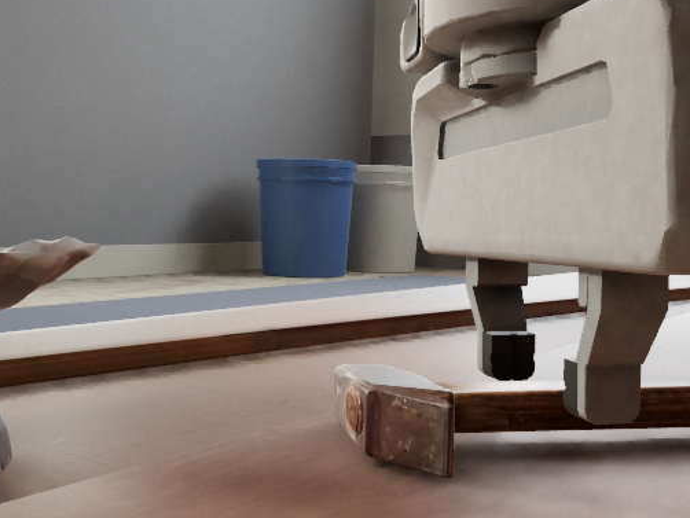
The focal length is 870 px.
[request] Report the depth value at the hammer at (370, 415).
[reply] 27.9 centimetres.
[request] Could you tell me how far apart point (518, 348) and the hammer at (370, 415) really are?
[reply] 7.8 centimetres.
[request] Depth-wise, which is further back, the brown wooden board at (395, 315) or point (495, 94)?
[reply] The brown wooden board at (395, 315).
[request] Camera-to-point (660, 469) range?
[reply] 28.2 centimetres.
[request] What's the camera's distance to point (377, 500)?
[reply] 24.4 centimetres.
